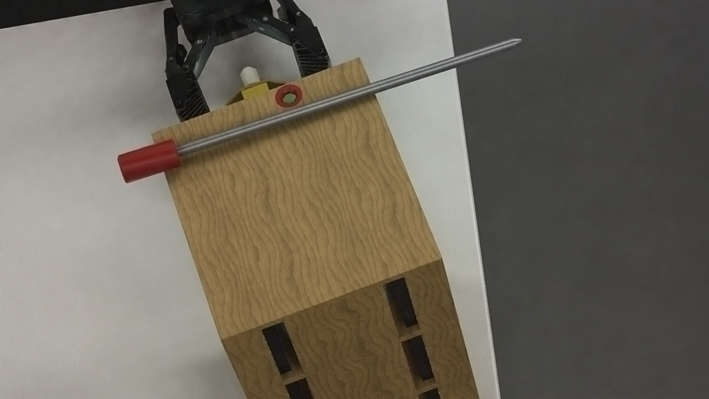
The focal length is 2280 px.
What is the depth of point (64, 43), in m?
2.029
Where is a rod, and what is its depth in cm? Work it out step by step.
Pixel: (159, 156)
Edges: (120, 170), (521, 40)
Apparent size = sqrt((521 - 120)^2 + (170 - 40)^2) = 422 px
Real size ≈ 29.9 cm
Depth = focal length * real size / apparent size = 2280 * 29.9 / 422 = 161.5 cm
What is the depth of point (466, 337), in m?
1.809
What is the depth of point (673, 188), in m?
2.759
